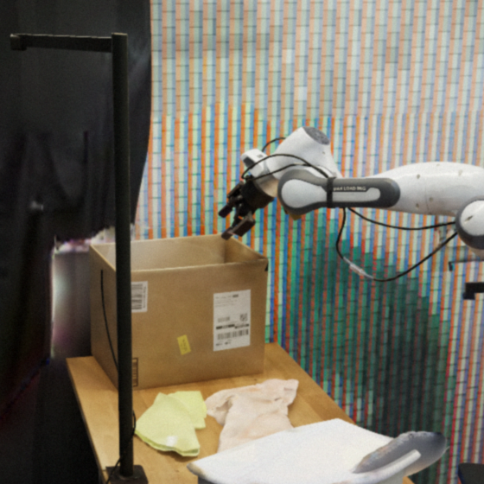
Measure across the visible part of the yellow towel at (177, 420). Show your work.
Actual size ≈ 14.2 cm
Opposite edges: (144, 412), (205, 427)
Size in pixels = √((205 − 144)² + (427 − 412)²) = 63 px
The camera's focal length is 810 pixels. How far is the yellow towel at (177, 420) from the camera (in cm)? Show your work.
Depth = focal length × actual size / size in pixels = 810 × 14.2 / 63 = 182.6 cm
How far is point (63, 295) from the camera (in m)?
2.367
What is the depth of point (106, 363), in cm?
209.8
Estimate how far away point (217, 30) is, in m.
2.339
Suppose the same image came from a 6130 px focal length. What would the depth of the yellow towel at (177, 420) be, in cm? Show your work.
Depth = focal length × actual size / size in pixels = 6130 × 14.2 / 63 = 1381.7 cm
